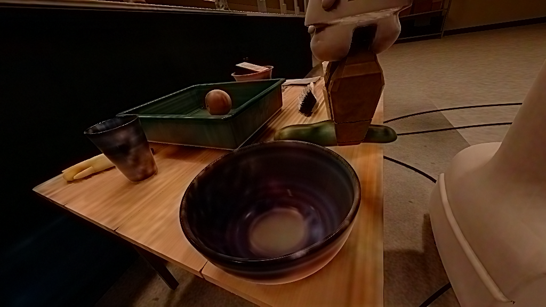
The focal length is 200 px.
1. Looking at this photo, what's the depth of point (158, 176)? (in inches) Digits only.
13.6
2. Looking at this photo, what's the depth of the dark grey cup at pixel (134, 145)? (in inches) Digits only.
12.2
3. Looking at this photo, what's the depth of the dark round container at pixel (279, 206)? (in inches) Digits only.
9.0
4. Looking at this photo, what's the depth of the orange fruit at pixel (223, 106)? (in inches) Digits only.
20.4
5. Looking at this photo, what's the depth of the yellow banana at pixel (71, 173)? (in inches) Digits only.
14.6
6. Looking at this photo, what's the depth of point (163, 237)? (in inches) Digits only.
9.0
